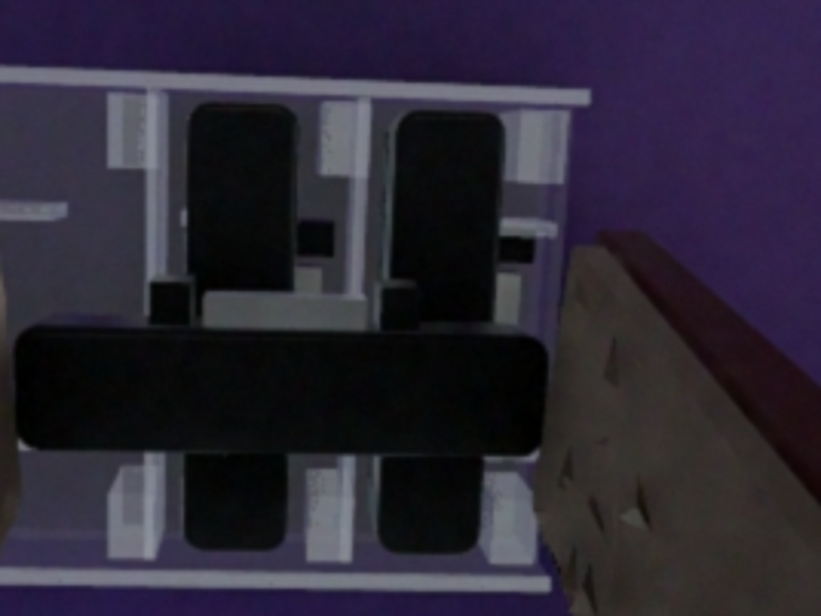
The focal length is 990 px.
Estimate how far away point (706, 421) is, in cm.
4.8
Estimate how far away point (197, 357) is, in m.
0.071
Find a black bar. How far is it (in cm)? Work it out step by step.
Location: (476, 372)
Opposite edges: (12, 361), (548, 369)
Size in the image = sqrt((548 - 12)^2 + (369 - 361)^2) = 536 px
Actual size ≈ 3.9 cm
Distance = focal length * actual size / size in the image = 990 * 3.9 / 536 = 7.2 cm
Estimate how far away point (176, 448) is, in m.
0.073
